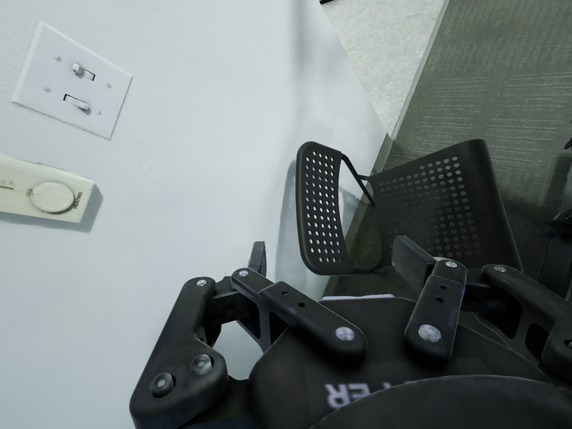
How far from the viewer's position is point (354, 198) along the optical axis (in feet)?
3.833

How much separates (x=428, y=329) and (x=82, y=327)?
0.609 m

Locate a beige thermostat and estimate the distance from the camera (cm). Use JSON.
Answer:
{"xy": [11, 176], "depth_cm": 30.7}

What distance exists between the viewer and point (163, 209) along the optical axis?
1.642 feet

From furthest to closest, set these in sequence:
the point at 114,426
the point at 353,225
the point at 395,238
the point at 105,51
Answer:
the point at 353,225
the point at 114,426
the point at 105,51
the point at 395,238

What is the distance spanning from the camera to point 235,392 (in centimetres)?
6.8

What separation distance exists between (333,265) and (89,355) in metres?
0.561

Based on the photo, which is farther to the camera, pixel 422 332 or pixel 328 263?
pixel 328 263

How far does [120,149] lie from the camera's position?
416 millimetres

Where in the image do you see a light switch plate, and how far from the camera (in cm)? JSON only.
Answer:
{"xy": [44, 66], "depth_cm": 32.3}

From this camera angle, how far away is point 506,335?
0.331 ft

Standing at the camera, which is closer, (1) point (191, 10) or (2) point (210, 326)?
(2) point (210, 326)

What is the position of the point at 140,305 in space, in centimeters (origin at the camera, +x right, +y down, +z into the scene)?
(-32.5, 20.4, 52.7)

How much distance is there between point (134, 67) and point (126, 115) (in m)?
0.080

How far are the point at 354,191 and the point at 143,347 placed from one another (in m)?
0.990

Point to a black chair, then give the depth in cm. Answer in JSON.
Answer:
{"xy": [482, 196], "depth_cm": 67.3}

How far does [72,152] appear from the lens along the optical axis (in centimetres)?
37.3

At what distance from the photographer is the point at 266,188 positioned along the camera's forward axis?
706 mm

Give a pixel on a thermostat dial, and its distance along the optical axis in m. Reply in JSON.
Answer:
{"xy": [61, 194], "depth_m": 0.341}

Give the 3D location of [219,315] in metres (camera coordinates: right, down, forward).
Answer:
(-0.030, 0.046, 0.107)

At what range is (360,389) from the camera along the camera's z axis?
6.2cm
